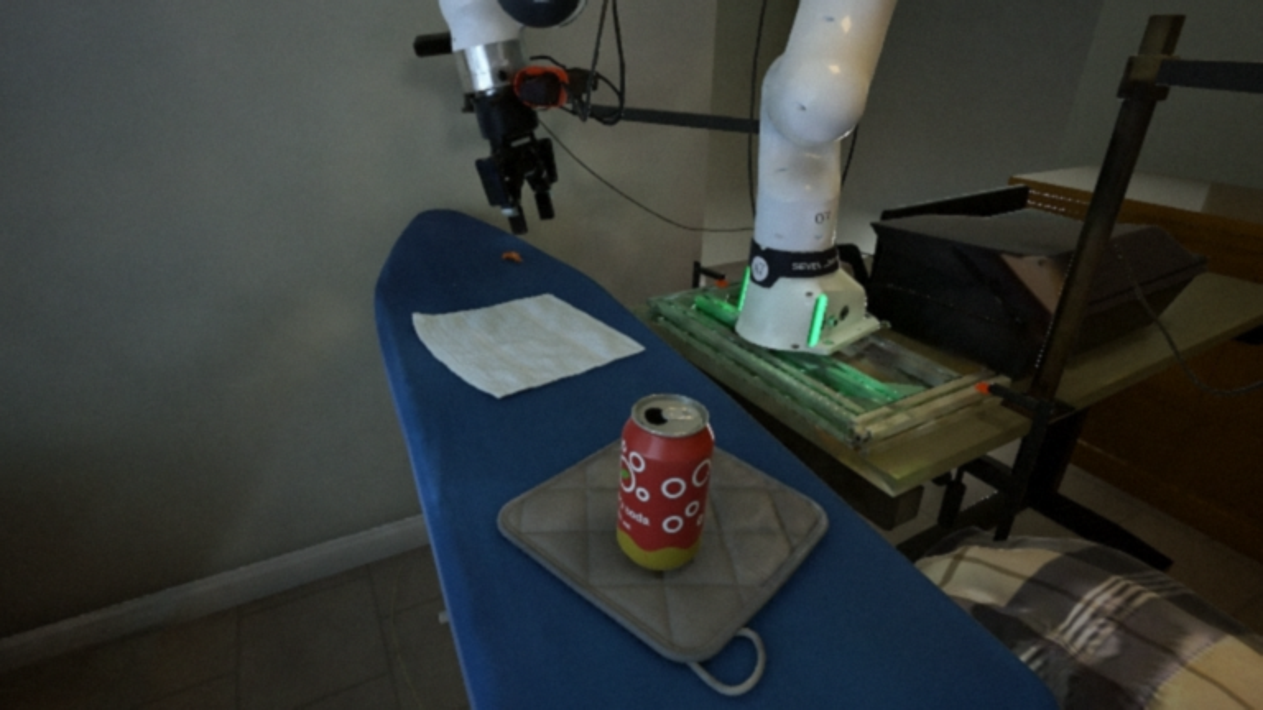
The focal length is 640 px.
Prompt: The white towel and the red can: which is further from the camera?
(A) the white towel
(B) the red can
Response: (A) the white towel

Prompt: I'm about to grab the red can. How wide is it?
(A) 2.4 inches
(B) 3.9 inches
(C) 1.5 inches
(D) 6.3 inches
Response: (A) 2.4 inches

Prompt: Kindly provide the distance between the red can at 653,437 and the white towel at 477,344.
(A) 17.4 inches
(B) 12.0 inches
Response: (A) 17.4 inches

